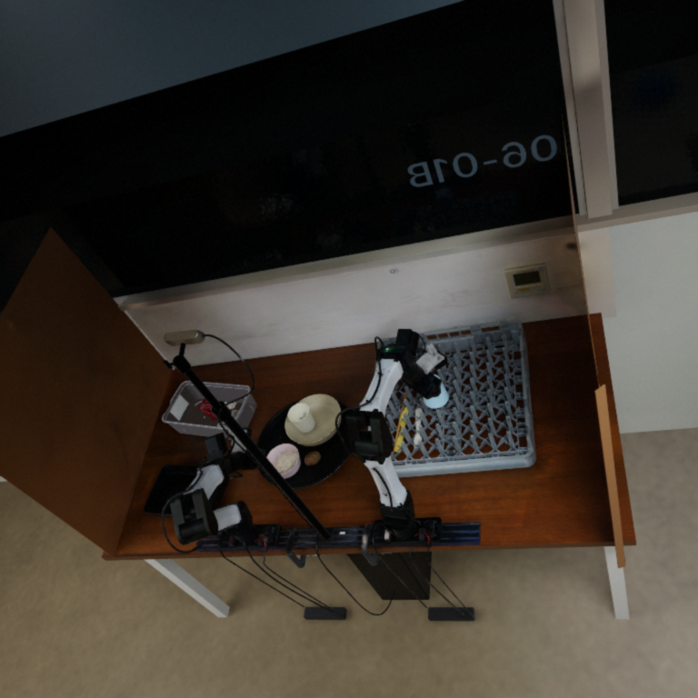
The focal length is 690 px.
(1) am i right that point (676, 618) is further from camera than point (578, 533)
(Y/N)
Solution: Y
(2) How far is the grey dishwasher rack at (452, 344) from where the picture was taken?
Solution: 2.33 metres
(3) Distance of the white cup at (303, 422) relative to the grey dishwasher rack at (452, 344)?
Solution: 0.57 metres
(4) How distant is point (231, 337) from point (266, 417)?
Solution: 0.36 metres
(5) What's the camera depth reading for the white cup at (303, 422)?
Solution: 2.28 metres
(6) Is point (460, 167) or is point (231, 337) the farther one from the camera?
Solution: point (231, 337)
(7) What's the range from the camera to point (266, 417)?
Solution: 2.46 metres
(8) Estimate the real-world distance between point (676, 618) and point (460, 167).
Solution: 1.64 metres
